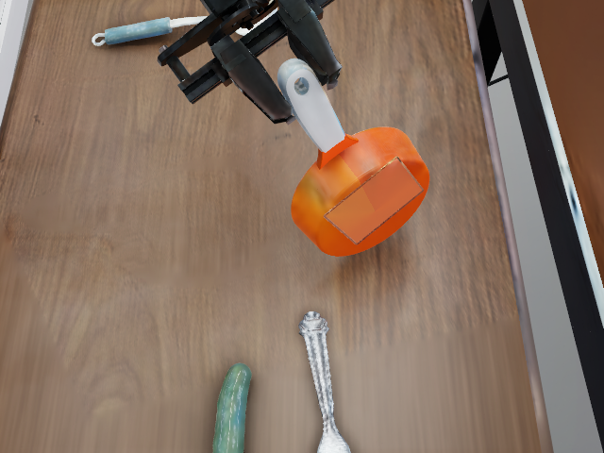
front-most of the orange pot at 362,192, the surface at 81,211: the orange pot at 362,192
d(the orange pot at 362,192, the green cucumber at 227,433): 167 mm
nearer the camera, the white ladle at 151,30 or the green cucumber at 227,433: the green cucumber
direct distance the white ladle at 151,30–the grey fork at 320,369: 322 mm
